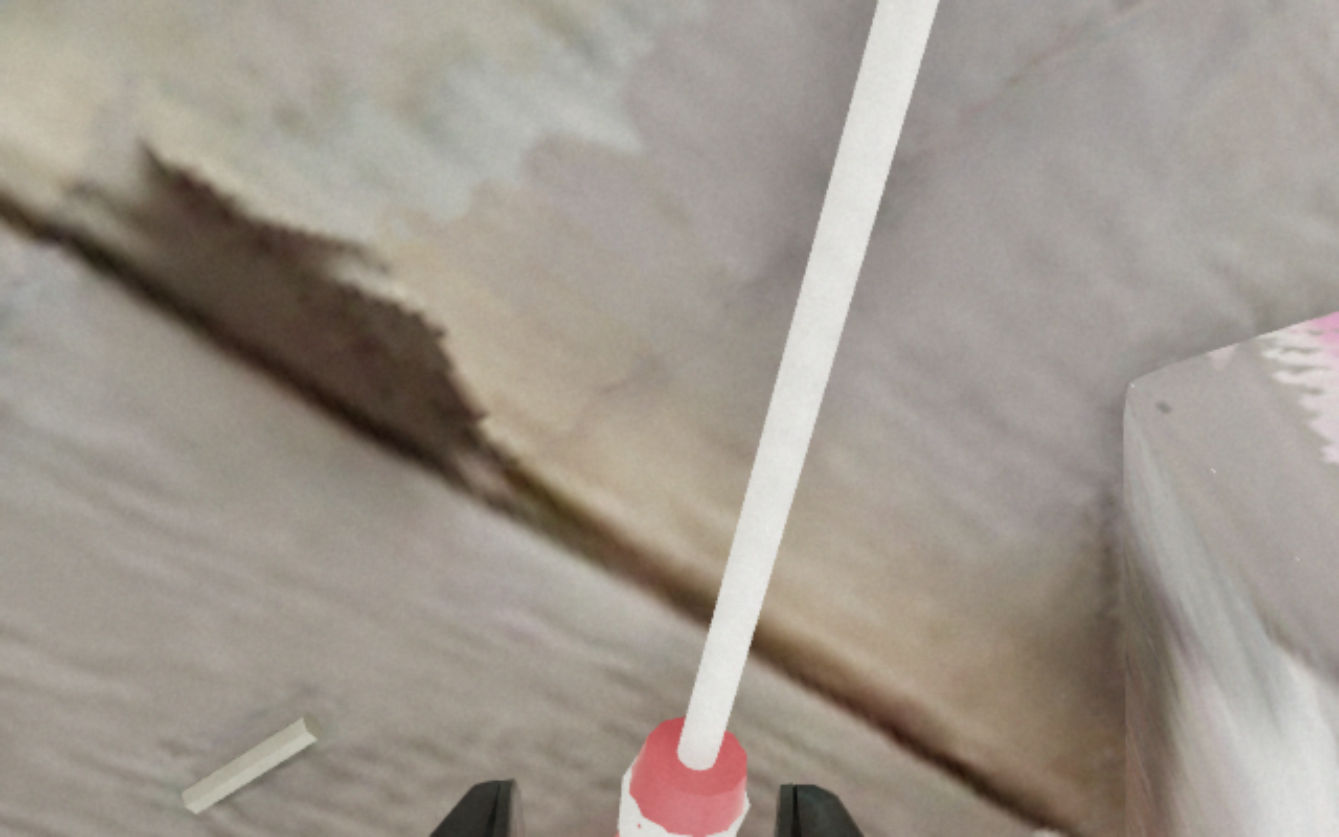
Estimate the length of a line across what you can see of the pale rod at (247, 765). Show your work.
True size ≈ 1.5 cm
Opposite edges: (184, 805), (318, 722)
Size in the image = √((318 - 184)² + (805 - 722)²) = 158 px
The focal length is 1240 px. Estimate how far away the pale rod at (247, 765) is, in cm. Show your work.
Distance from the camera = focal length × true size / size in the image = 1240 × 1.5 / 158 = 11.8 cm
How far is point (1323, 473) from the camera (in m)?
0.094
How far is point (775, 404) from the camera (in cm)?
9.7
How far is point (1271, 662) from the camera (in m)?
0.092
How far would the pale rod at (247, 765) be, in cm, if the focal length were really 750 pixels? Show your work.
Distance from the camera = focal length × true size / size in the image = 750 × 1.5 / 158 = 7.1 cm
